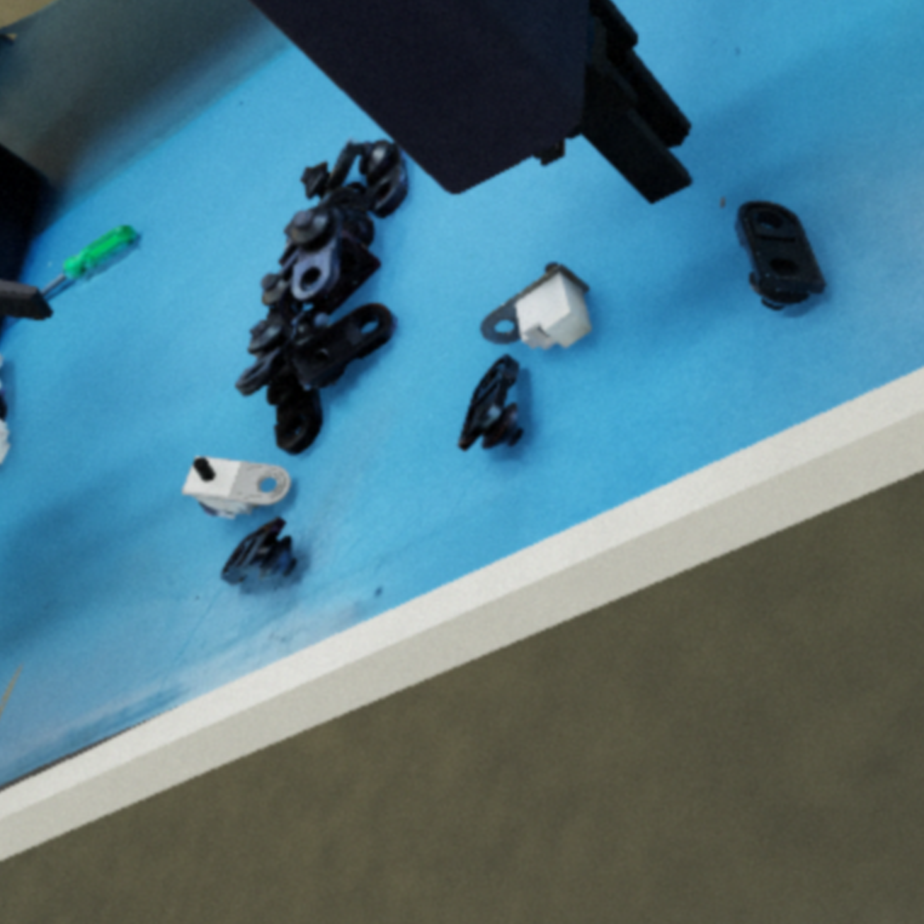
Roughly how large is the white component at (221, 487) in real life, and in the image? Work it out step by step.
Real size ≈ 4.0 cm
Edge pixels: (184, 483), (286, 495)
Size in pixels = √((286 - 184)² + (495 - 483)²) = 103 px
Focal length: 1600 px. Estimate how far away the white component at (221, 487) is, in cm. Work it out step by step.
Depth = focal length · real size / size in pixels = 1600 · 4.0 / 103 = 62.1 cm
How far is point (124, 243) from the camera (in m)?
0.83
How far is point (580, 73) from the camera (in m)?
0.42
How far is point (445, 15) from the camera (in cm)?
38.2
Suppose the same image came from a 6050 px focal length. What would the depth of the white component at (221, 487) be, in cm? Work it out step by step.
Depth = focal length · real size / size in pixels = 6050 · 4.0 / 103 = 235.0 cm
